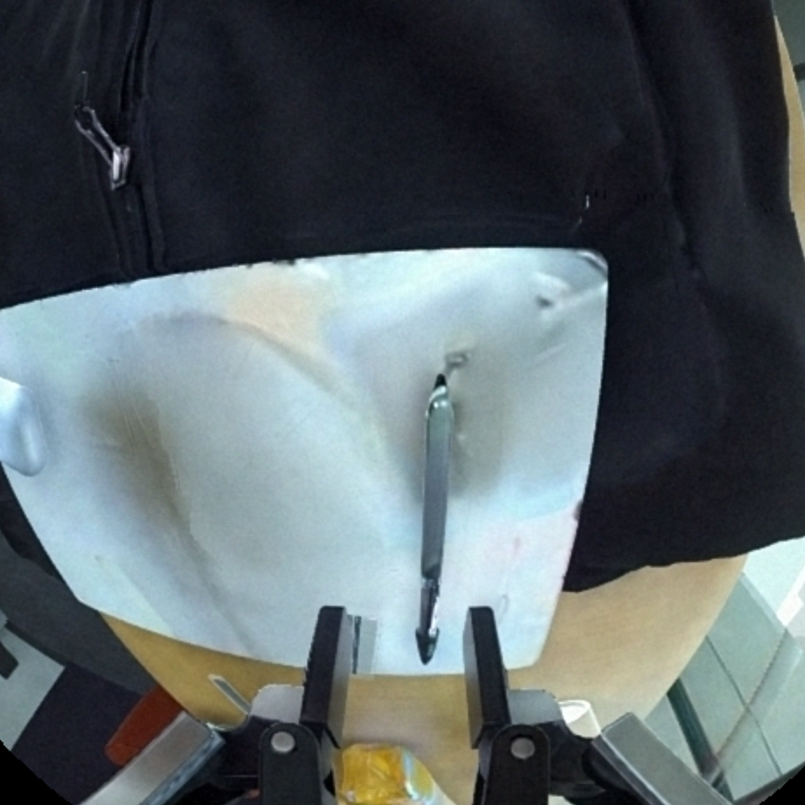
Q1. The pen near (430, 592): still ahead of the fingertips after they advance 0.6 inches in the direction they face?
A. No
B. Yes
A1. B.

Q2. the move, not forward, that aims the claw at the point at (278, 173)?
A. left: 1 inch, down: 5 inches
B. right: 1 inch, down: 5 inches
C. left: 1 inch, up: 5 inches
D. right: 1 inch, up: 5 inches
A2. C.

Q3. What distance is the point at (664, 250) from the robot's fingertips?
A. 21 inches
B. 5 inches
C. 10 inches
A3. B.

